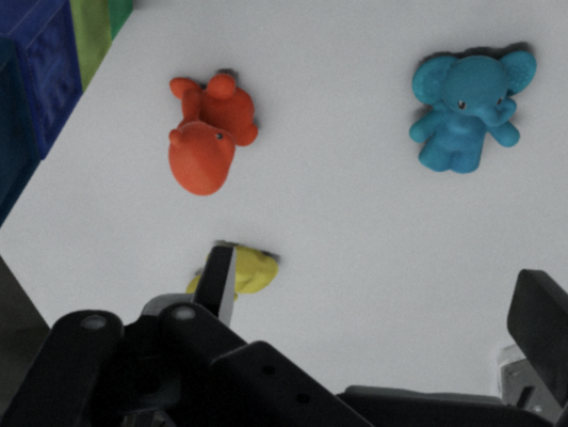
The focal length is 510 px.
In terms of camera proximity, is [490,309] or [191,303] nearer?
[191,303]

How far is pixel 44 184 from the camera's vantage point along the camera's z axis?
43.1 centimetres

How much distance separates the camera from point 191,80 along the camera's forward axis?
35.8 cm

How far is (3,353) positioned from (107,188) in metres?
1.685

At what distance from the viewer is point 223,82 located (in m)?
0.344

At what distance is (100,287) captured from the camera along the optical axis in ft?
1.730

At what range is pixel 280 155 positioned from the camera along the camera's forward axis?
40.5 centimetres

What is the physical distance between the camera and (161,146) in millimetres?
402

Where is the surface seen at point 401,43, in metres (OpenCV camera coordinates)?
(0.077, -0.112, 0.340)

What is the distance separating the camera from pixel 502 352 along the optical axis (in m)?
0.580

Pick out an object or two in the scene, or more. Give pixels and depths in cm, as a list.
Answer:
- red orange toy animal [205,140]: 31.7 cm
- light green block [90,24]: 24.7 cm

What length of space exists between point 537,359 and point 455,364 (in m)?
0.504

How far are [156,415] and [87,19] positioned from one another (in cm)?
60.0

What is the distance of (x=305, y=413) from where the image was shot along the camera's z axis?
0.080m

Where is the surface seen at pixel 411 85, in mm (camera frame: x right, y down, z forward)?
(89, -89, 361)

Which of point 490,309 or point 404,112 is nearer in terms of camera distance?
point 404,112

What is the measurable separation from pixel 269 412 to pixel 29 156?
16.3 centimetres

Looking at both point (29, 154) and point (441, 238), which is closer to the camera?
point (29, 154)
